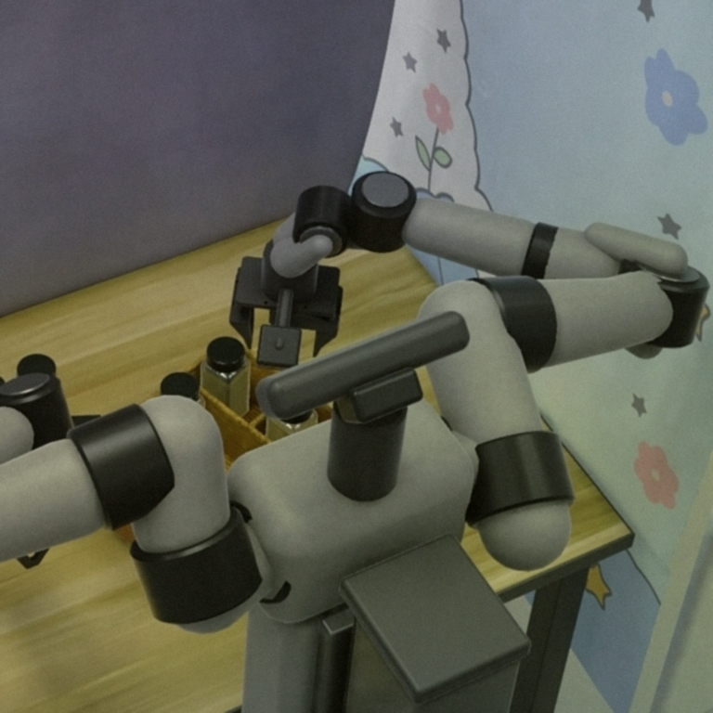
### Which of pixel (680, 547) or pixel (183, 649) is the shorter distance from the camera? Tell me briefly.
pixel (183, 649)

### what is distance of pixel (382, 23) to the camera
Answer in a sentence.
It's roughly 2.64 meters from the lens.

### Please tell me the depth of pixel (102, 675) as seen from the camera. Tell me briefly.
Depth: 2.33 meters.

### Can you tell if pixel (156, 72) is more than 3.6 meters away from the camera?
No.

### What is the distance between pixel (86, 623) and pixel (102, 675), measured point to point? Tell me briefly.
approx 0.07 meters

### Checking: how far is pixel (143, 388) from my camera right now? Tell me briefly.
Somewhere near 2.59 meters.

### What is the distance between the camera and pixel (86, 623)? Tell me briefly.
About 2.37 meters from the camera.

